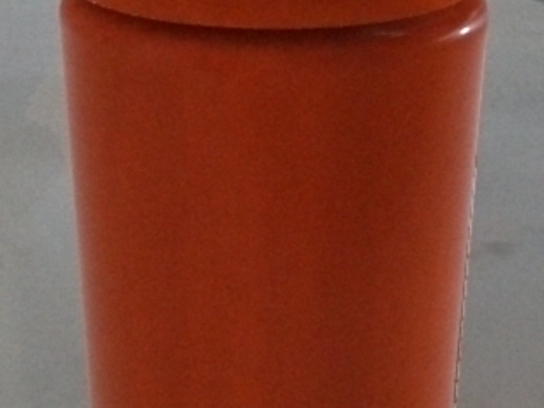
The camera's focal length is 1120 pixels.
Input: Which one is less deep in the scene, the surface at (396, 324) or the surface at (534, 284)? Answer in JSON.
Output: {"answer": "surface at (396, 324)"}
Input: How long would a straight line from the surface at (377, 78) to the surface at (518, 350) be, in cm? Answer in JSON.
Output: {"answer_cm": 13.3}
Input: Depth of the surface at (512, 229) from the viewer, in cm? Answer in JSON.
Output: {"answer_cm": 29.0}
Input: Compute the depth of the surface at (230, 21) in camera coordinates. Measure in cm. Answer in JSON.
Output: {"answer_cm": 11.6}
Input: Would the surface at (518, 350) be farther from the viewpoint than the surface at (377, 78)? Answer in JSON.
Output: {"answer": true}
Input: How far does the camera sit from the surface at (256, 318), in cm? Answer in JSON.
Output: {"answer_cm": 12.9}
